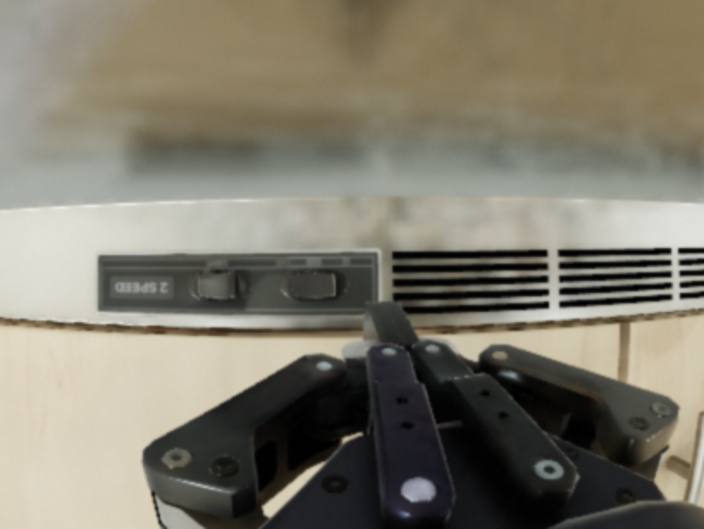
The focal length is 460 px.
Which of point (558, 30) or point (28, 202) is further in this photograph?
point (28, 202)

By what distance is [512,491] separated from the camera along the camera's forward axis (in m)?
0.074

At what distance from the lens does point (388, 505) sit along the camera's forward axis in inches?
2.67

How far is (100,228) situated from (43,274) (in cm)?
4.4

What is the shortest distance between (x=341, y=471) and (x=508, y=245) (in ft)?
0.561

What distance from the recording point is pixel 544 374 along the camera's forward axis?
112mm

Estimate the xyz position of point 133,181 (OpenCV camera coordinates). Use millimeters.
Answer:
(-103, -39, 199)

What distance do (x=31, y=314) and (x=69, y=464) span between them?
0.087 metres

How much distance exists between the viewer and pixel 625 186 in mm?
218

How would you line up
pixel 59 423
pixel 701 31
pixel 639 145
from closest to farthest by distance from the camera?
pixel 701 31, pixel 639 145, pixel 59 423

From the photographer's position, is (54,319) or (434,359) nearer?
(434,359)

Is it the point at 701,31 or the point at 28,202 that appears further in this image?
the point at 28,202

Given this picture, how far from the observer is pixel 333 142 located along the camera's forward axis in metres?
0.182

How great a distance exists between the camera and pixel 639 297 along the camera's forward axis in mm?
229

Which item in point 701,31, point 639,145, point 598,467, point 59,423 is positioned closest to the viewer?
point 598,467

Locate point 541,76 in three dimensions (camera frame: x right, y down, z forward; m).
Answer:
(0.069, -0.065, 0.147)

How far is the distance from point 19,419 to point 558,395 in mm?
261

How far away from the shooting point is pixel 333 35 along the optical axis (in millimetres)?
129

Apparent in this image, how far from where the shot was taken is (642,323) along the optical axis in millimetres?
223

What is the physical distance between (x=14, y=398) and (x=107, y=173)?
0.142 meters

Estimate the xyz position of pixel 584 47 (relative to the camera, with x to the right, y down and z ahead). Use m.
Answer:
(0.081, -0.071, 0.132)

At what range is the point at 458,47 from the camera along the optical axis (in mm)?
135

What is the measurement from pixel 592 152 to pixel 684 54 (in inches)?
2.68
